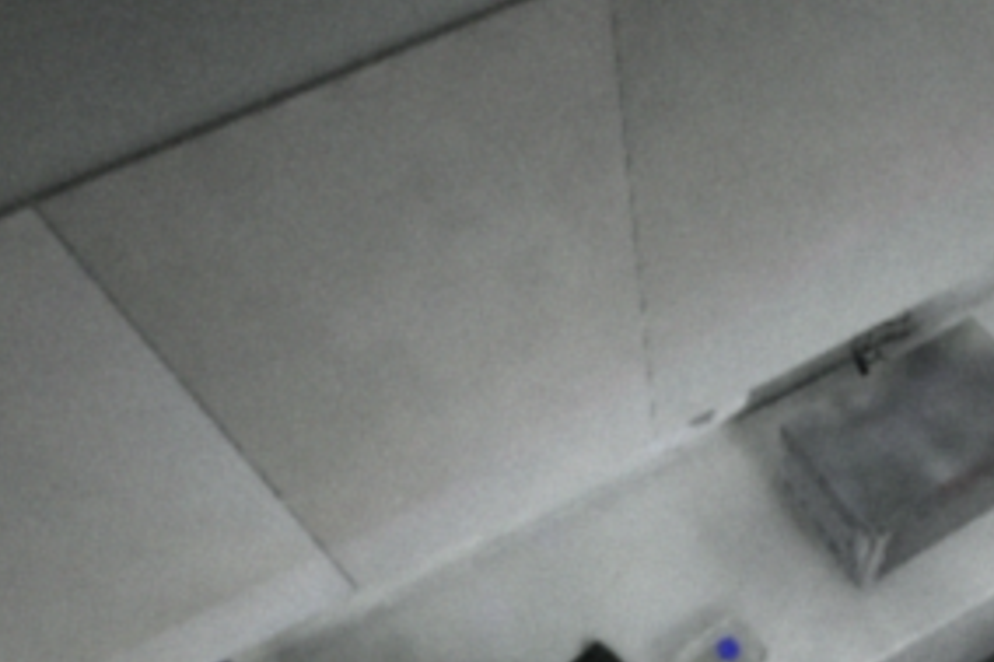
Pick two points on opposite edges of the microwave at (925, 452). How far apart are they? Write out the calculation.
Actual span ≈ 35.8 cm
Edges: (875, 368), (968, 524)
Span in pixels = √((968 - 875)² + (524 - 368)²) = 182 px
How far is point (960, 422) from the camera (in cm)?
177.8
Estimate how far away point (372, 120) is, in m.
0.75
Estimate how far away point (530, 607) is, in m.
1.94
